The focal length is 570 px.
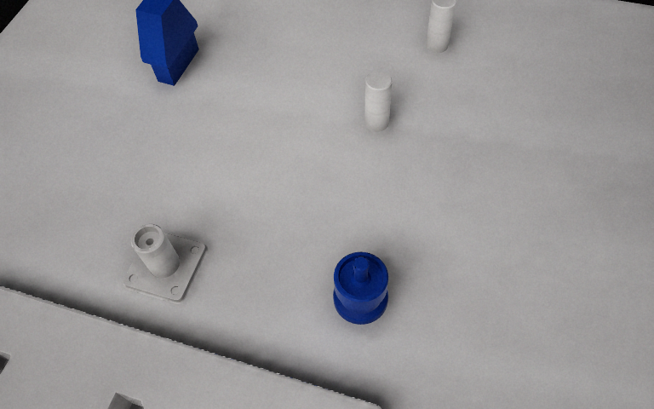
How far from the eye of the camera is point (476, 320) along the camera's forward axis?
5.69 inches

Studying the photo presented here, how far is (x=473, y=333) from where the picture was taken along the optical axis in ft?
0.47

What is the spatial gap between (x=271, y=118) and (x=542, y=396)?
110 mm

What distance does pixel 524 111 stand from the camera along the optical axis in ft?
0.59

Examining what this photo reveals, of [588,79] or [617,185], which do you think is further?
[588,79]

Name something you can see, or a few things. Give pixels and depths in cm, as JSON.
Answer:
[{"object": "blue stepped cylinder", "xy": [353, 282], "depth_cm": 13.7}]

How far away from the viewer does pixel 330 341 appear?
144mm

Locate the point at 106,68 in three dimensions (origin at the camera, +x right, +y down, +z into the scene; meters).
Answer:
(-0.076, -0.047, 0.197)

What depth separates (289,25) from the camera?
0.20 meters

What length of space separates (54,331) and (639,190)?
16.0cm

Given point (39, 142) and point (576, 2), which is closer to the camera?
point (39, 142)

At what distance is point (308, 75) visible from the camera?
0.19 metres

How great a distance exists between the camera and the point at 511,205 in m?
0.16

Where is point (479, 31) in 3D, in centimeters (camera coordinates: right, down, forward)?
(5.3, -6.0, 19.8)

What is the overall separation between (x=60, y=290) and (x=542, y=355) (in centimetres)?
12.6

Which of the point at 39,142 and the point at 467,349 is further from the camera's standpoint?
the point at 39,142

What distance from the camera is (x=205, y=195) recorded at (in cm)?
16.8

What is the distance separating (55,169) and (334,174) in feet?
0.28
